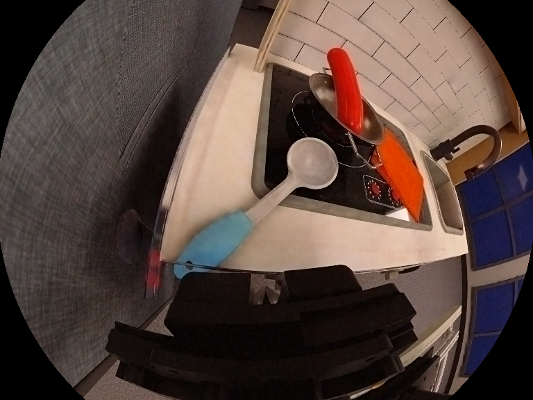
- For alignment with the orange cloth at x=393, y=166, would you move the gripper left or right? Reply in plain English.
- Right!
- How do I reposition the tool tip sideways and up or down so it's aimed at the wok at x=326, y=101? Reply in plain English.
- Move 3.0 inches right and 6.3 inches up.
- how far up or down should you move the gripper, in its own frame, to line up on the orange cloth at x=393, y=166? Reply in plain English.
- The gripper should go 3.6 inches up.
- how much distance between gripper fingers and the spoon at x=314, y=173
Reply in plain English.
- 4.1 inches from the fingertips.
